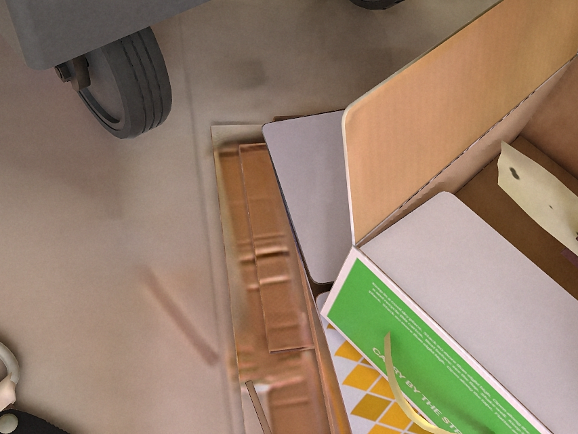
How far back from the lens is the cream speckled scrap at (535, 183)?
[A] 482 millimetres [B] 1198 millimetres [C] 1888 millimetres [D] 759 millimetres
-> [A]
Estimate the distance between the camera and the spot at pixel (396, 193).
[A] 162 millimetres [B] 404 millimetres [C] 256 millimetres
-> [B]
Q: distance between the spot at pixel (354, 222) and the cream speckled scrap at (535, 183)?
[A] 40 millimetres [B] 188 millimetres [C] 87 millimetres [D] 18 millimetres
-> [B]
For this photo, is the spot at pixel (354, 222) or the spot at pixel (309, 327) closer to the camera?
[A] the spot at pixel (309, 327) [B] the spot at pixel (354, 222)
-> [B]
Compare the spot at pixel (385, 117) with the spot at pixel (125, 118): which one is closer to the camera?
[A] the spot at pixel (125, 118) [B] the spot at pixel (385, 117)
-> [B]
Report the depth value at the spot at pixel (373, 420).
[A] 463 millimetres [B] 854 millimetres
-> [A]
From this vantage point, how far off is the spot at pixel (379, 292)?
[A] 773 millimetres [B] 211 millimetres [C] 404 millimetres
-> [C]
